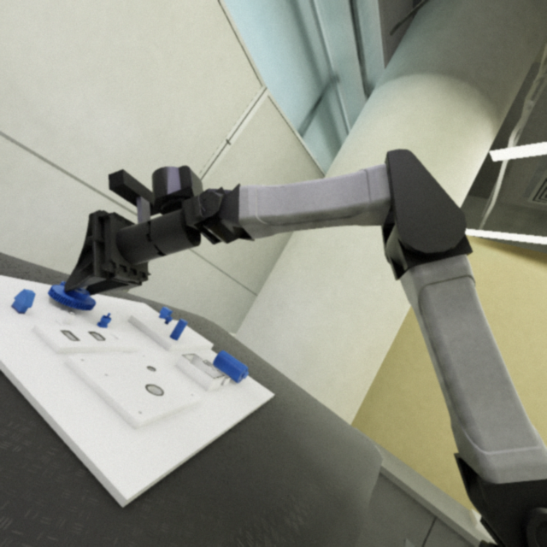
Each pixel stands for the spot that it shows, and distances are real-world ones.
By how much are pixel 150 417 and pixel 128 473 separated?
0.193 ft

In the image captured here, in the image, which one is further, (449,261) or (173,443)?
(449,261)

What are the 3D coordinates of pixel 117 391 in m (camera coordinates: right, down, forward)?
(-0.152, 0.115, 0.263)

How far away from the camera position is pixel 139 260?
395 mm

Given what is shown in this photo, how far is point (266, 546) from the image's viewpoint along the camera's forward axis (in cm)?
21.0

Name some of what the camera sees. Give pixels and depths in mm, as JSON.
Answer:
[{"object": "blue peg", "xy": [26, 302], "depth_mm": 320}, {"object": "large blue cylinder", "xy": [228, 367], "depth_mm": 481}]

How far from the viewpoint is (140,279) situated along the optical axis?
421mm

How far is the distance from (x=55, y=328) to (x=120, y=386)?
11.7 cm

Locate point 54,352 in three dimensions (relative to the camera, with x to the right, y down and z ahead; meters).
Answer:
(-0.230, 0.083, 0.282)

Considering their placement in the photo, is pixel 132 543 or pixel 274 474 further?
pixel 274 474

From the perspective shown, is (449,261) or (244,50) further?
(244,50)

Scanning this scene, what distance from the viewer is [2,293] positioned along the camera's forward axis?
0.342 meters

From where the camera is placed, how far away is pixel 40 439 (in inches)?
7.49

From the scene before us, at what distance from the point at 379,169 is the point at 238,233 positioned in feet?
0.652

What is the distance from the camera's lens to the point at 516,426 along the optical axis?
0.765 ft

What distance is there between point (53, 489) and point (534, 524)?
0.342 m

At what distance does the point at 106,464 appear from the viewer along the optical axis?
7.57 inches

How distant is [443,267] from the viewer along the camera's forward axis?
270mm
